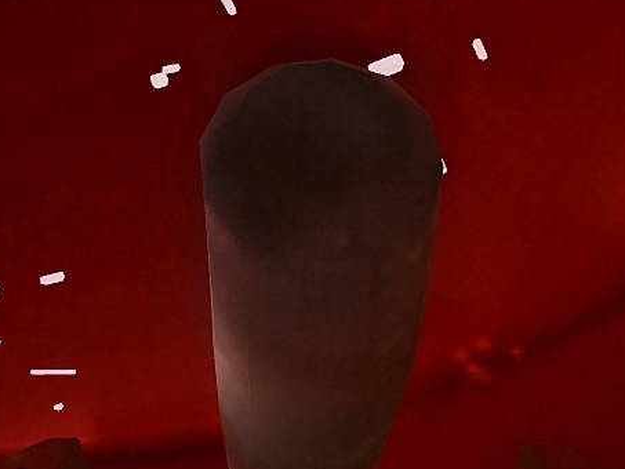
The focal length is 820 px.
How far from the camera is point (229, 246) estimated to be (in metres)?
0.07

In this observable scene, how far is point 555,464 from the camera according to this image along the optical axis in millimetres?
109

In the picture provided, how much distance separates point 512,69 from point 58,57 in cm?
4.6

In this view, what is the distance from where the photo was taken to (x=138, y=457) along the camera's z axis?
21.3 cm

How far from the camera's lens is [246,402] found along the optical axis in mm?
99

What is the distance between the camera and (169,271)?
4.71 inches

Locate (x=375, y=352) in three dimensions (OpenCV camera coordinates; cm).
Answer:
(0.6, 1.2, 8.4)

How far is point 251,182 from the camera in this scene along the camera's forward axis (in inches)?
2.62

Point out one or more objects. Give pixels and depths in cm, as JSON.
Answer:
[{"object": "long brown-grey cylinder", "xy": [298, 346], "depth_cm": 7.9}]

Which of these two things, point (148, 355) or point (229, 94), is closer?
point (229, 94)

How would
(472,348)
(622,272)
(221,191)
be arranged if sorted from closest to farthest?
(221,191)
(622,272)
(472,348)

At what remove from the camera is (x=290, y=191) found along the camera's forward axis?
6.6cm

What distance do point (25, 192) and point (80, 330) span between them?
4.4cm

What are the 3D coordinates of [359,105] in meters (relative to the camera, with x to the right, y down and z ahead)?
(0.004, -0.011, 0.070)

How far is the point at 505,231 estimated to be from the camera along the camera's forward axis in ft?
0.40

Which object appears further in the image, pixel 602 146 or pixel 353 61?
pixel 602 146

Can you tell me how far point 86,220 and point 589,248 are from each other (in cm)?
7.9
